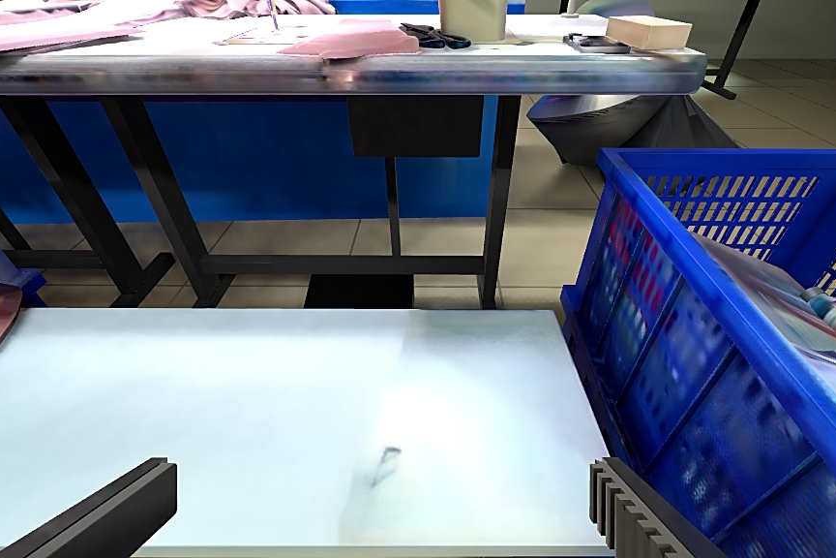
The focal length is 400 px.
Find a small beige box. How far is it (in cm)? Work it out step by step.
Position in the image: (651, 37)
Edges: (607, 26), (686, 40)
Size in the image = sqrt((686 - 607)^2 + (40 - 26)^2) = 80 px
Real size ≈ 12.2 cm
Distance = focal length * real size / size in the image = 400 * 12.2 / 80 = 61.0 cm
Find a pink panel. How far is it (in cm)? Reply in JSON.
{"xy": [391, 38], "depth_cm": 60.4}
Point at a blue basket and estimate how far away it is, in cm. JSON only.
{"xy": [754, 404], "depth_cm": 34.6}
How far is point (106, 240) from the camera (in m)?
1.095
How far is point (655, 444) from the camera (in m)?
0.500
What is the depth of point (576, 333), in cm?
73.7
